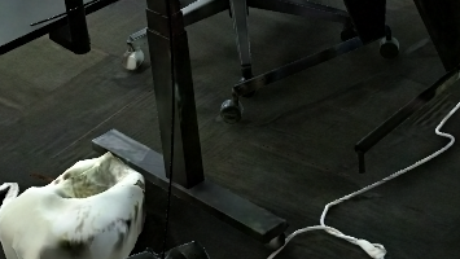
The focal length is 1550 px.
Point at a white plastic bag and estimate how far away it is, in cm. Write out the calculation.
Position in the image: (96, 233)
Edge pixels: (2, 248), (144, 205)
Span in pixels = √((144 - 2)² + (248 - 205)²) = 148 px
Real span ≈ 32.0 cm
Distance = focal length · real span / span in pixels = 1550 · 32.0 / 148 = 335.1 cm
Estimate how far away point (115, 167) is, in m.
3.571
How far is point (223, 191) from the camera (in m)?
3.491
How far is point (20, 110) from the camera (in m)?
4.002
